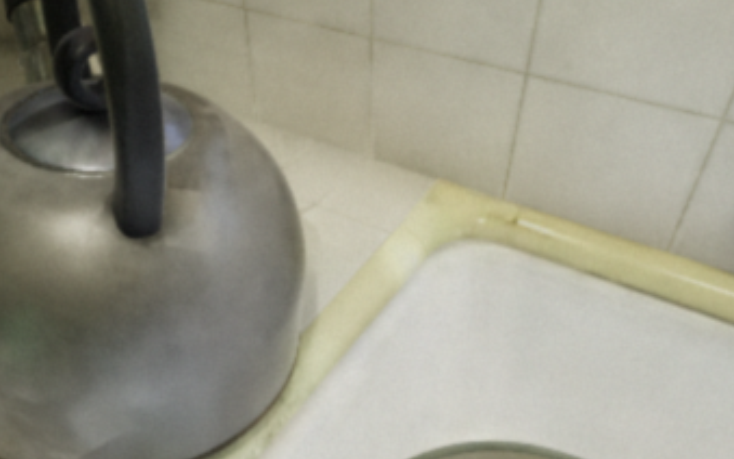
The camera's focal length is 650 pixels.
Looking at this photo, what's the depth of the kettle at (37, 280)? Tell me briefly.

Approximately 22.8 centimeters.

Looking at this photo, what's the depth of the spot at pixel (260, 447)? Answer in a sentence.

It's about 32.7 centimeters away.

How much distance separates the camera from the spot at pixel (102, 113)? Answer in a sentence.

The camera is 26.1 centimeters from the spot at pixel (102, 113).

